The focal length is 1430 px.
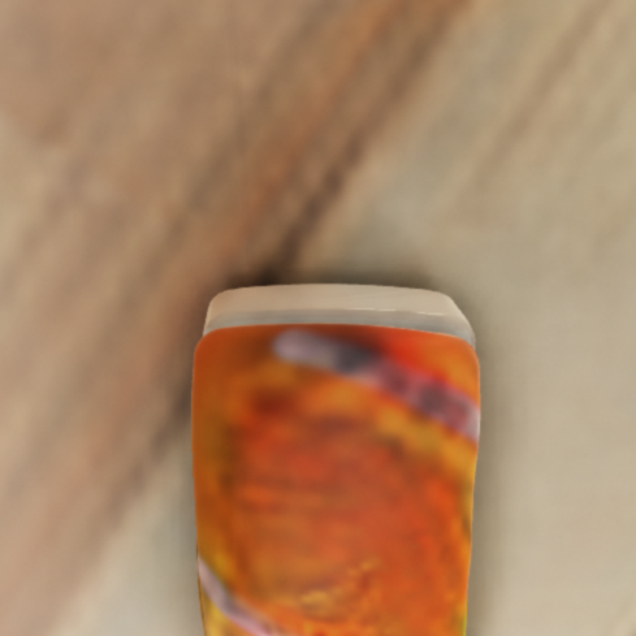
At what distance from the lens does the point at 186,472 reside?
6.76 inches

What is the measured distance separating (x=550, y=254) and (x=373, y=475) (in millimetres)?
43

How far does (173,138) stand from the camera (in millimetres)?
170

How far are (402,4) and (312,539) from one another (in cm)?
6.5

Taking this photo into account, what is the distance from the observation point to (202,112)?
6.69 inches

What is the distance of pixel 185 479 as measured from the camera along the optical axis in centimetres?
17.2

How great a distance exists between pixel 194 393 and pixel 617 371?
54mm

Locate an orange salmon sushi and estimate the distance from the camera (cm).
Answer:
(389, 405), 14.4 cm

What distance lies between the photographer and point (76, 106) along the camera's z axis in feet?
0.557

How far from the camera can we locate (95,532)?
6.76 inches

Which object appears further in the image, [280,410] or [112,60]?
[112,60]

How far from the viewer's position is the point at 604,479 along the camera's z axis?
0.173 meters

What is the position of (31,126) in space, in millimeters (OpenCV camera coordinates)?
(-34, -22, 170)

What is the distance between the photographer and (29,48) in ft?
0.555

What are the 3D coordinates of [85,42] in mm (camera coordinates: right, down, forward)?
(-27, -32, 169)
